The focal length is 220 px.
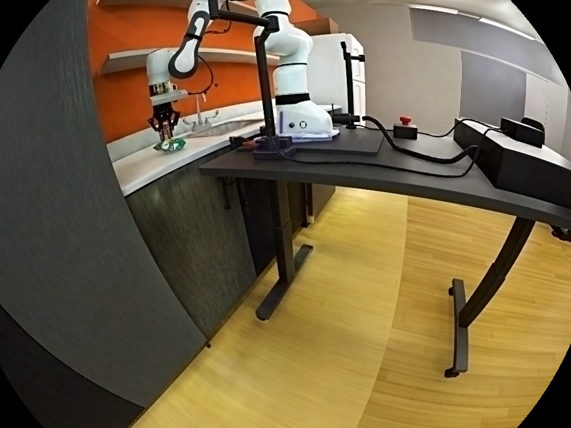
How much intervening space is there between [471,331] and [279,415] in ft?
3.471

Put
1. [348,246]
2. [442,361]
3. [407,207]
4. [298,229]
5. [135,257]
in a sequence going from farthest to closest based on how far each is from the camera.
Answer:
[407,207], [298,229], [348,246], [442,361], [135,257]

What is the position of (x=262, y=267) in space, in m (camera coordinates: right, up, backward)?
(-0.131, -0.302, -1.205)

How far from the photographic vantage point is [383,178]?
39.0 cm

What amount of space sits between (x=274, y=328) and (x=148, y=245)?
74.5 cm

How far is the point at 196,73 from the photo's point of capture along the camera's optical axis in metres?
1.169

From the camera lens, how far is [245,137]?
0.868 metres

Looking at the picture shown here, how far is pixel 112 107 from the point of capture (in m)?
0.772

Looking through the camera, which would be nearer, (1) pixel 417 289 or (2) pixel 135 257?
(2) pixel 135 257

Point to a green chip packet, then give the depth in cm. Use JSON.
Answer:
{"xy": [173, 143], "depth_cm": 72.3}

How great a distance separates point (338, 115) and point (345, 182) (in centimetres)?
30.4

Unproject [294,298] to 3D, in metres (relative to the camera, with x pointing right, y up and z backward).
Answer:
(0.049, -0.472, -1.156)

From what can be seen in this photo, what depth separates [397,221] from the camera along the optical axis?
1.691m

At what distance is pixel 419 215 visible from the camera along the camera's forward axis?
1733 mm

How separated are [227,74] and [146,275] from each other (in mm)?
1531

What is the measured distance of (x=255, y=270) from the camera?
1.135 m

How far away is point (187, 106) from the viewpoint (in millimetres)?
1194

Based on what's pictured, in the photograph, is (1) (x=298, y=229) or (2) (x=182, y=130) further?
(1) (x=298, y=229)
